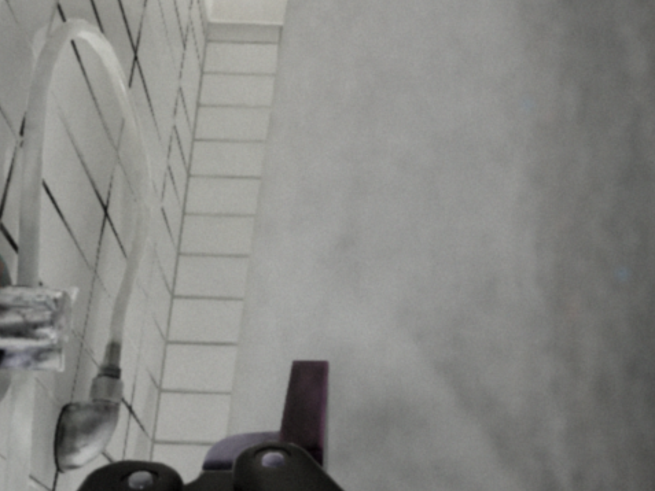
measured depth of the white shower hose at (28, 178) ... 56.4cm
farther from camera (the spot at (565, 141) vs the spot at (223, 458)) ... The spot at (565, 141)
the spot at (346, 158) vs the spot at (146, 490) closest ... The spot at (146, 490)
the spot at (507, 336) depth from viewpoint ... 15.1cm
lens-to-spot at (361, 199) distance ... 19.5cm
straight-line distance the white shower hose at (28, 178) to the spot at (361, 199) ... 43.3cm
measured distance the spot at (146, 490) to the spot at (565, 141) ... 10.9cm
